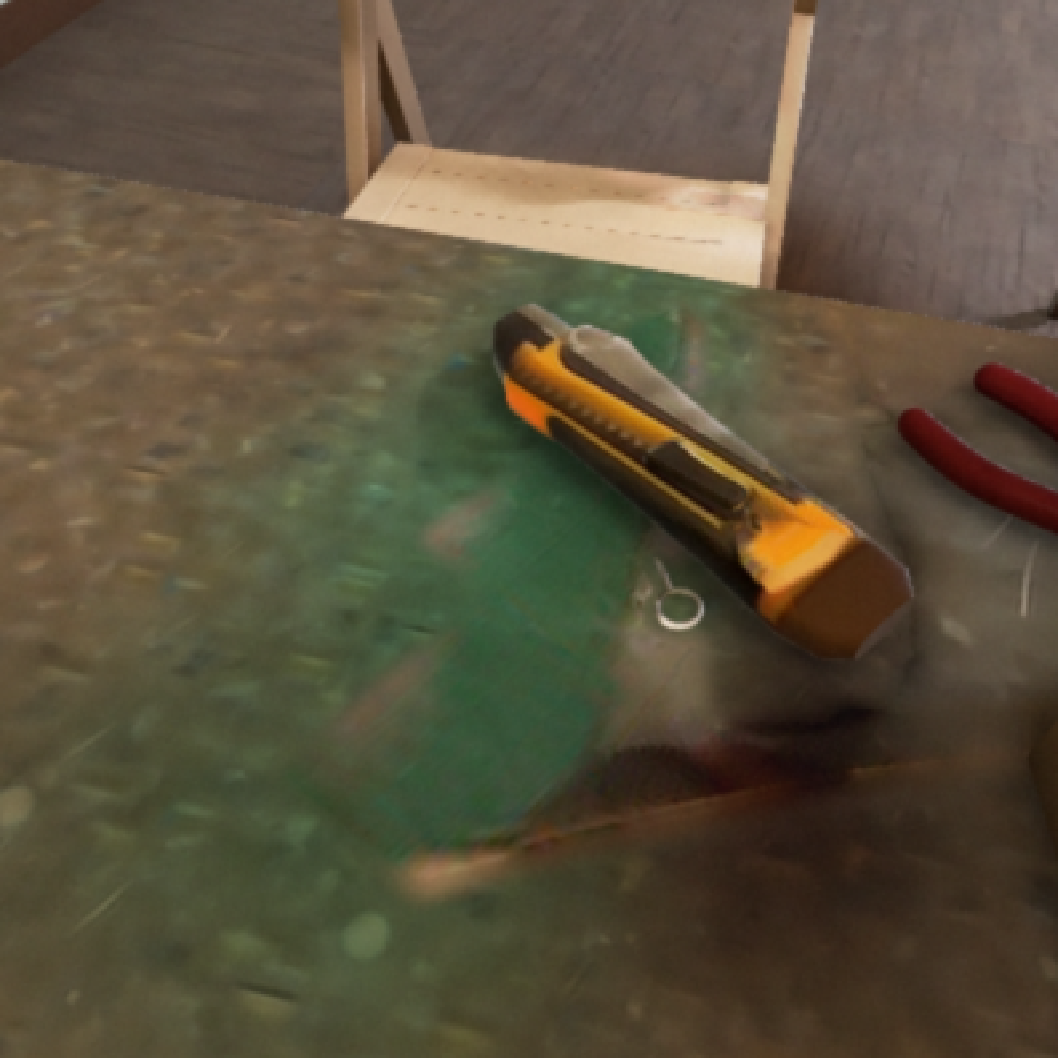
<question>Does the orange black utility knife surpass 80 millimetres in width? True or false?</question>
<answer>false</answer>
